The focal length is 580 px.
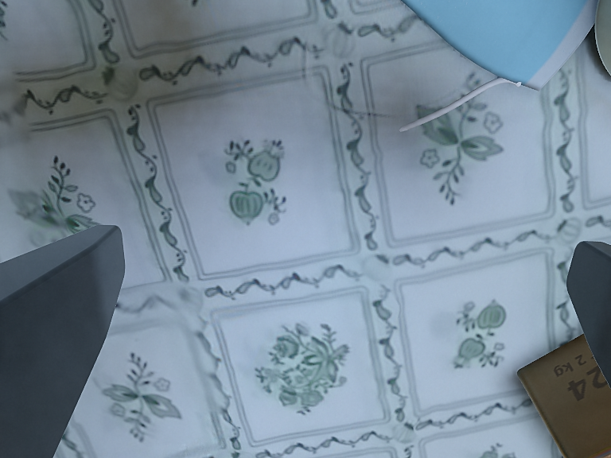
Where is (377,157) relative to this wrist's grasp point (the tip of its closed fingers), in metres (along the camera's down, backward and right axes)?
(-0.036, -0.129, 0.022)

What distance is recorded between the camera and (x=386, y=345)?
11.13 inches

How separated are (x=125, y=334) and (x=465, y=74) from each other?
0.193 metres

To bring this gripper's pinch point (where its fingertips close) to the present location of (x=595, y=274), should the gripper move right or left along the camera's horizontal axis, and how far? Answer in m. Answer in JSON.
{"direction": "right", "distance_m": 0.043}

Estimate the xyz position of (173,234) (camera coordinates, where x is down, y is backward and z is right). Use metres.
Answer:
(0.002, -0.258, -0.059)

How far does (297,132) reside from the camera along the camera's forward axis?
0.238 metres

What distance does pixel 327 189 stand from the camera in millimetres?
245

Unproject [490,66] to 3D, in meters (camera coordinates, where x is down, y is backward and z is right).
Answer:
(-0.063, -0.226, 0.072)

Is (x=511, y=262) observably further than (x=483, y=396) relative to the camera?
No

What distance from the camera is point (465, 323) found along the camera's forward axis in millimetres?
280

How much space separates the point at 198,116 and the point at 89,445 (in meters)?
0.188

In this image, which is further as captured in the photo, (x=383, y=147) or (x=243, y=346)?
(x=243, y=346)

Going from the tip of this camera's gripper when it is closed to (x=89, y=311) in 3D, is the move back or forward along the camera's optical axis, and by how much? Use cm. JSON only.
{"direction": "back", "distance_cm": 1.8}

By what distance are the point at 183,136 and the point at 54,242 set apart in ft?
0.497

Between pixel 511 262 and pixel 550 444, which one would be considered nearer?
pixel 511 262

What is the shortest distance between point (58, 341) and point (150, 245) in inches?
7.00

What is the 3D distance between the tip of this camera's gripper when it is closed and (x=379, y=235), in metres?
0.147

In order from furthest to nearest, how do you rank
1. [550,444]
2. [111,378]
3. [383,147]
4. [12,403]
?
1. [550,444]
2. [111,378]
3. [383,147]
4. [12,403]

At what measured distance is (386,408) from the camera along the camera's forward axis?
29.7 cm

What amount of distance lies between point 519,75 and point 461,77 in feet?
0.072

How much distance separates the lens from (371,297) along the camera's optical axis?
0.886 ft

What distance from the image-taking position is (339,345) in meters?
0.280

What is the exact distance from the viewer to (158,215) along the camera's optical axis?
0.254 metres

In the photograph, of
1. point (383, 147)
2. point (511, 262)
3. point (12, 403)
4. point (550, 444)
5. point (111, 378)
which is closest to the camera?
point (12, 403)

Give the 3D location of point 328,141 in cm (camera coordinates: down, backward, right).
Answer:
(-3.6, -23.9, 0.9)

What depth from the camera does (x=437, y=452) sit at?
0.313 meters

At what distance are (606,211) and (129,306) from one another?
221 mm
